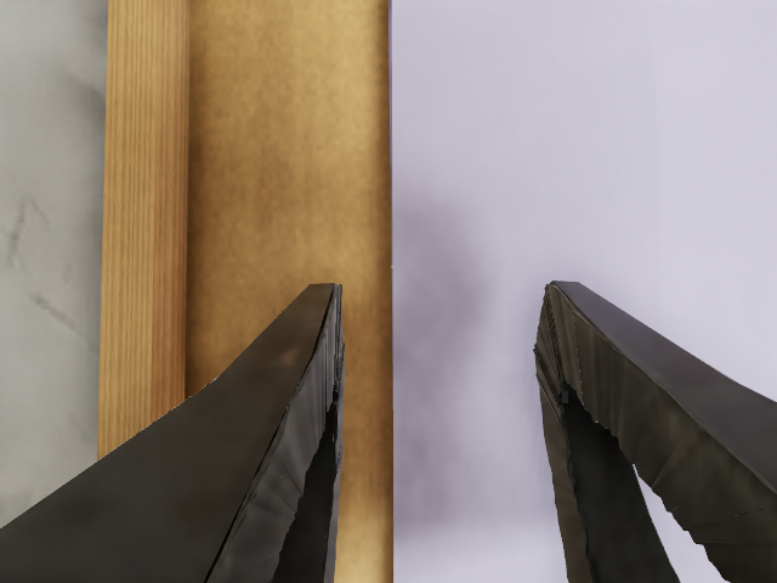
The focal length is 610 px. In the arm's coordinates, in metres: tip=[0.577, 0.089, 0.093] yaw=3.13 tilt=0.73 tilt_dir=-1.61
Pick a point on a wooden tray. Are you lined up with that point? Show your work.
Wooden tray: at (141, 89)
Spot straight below the gripper: (431, 322)
Gap right in the image ≈ -0.047 m
Gap up in the image ≈ 0.036 m
Image right, in the arm's axes = (cos(yaw), sin(yaw)) = (cos(3.13), sin(3.13)) = (-1.000, 0.012)
Image up, in the arm's axes = (-sin(yaw), cos(yaw)) = (-0.012, -1.000)
Move = gap right · image right + gap up · image up = -0.047 · (-1.000, 0.012) + 0.036 · (-0.012, -1.000) = (0.047, -0.037) m
New position = tip + move = (0.577, 0.089) + (0.047, -0.037) = (0.624, 0.052) m
Distance to move = √(0.047² + (-0.037)²) = 0.060 m
Lined up (within 0.02 m)? 0.060 ≥ 0.02, so no
